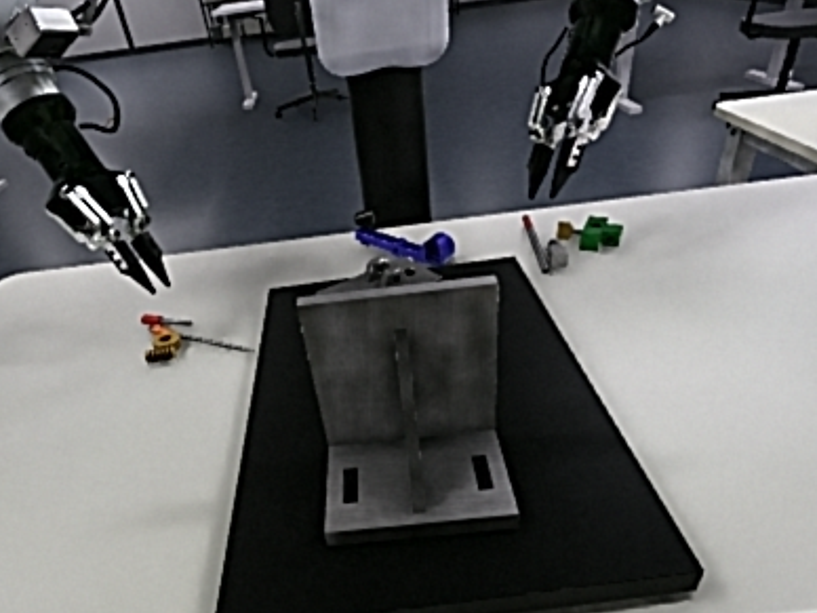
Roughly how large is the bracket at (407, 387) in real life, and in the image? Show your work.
Actual size ~ 15.5 cm
Opposite edges: (396, 286), (424, 537)
Size in the image = sqrt((424 - 396)**2 + (537 - 286)**2) = 253 px
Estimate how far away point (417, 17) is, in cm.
84.0
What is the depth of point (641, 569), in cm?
32.2
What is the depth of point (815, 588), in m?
0.325
